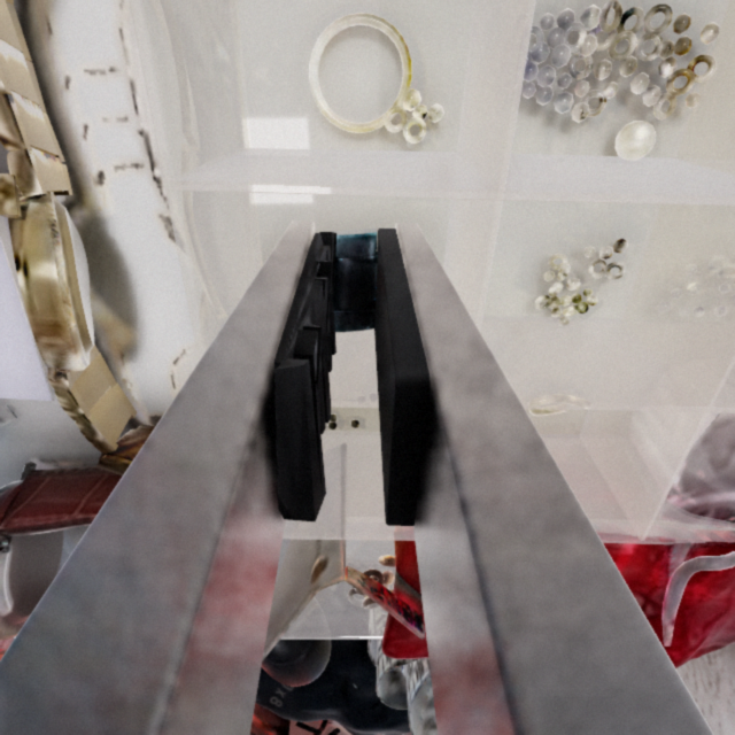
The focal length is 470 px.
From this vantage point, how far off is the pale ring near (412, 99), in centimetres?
8.6
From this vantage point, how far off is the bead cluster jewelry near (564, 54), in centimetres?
8.1
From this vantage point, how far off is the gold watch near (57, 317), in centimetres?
7.8
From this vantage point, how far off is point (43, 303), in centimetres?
7.6
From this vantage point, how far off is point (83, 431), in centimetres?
10.2
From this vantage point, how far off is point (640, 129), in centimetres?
8.7
